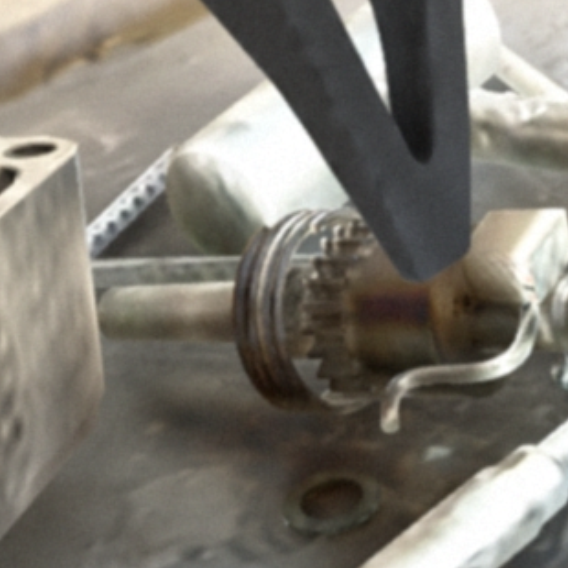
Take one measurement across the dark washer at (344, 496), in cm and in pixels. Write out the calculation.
Real size ≈ 2.2 cm
Edge pixels: (284, 517), (381, 485)
Apparent size = sqrt((381 - 284)^2 + (517 - 485)^2) = 102 px
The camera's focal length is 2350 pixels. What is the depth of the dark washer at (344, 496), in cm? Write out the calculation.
Distance = focal length * real size / apparent size = 2350 * 2.2 / 102 = 50.7 cm
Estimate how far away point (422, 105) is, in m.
0.313
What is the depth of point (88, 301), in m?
0.520
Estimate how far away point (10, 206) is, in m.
0.476
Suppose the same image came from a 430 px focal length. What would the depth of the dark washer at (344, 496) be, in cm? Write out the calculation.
Distance = focal length * real size / apparent size = 430 * 2.2 / 102 = 9.3 cm
